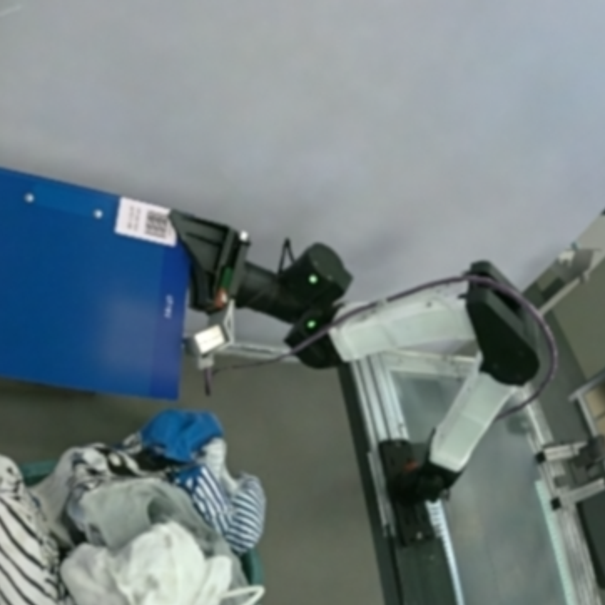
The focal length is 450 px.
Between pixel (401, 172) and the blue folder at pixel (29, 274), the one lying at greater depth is pixel (401, 172).
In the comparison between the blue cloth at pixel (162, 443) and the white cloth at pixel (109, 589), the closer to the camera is the white cloth.
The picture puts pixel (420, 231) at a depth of sixty-nine centimetres.
